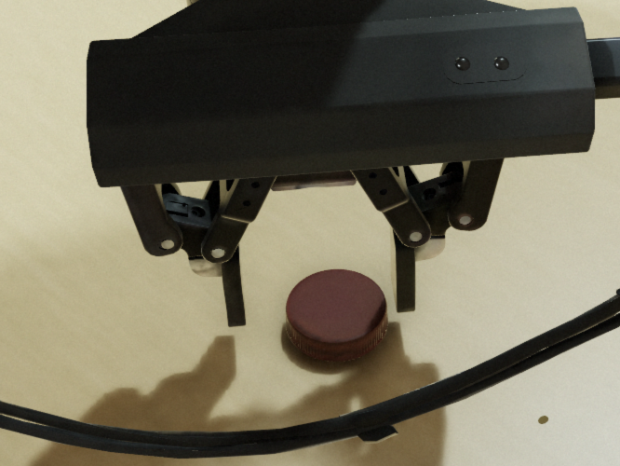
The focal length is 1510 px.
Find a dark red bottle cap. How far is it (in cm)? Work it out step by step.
Pixel: (323, 310)
Opposite edges: (286, 315), (388, 315)
Apparent size = 388 - 286 = 102 px
Real size ~ 4.0 cm
Depth = focal length * real size / apparent size = 1510 * 4.0 / 102 = 59.2 cm
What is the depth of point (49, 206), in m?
0.656
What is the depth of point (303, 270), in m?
0.626
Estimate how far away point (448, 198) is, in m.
0.552
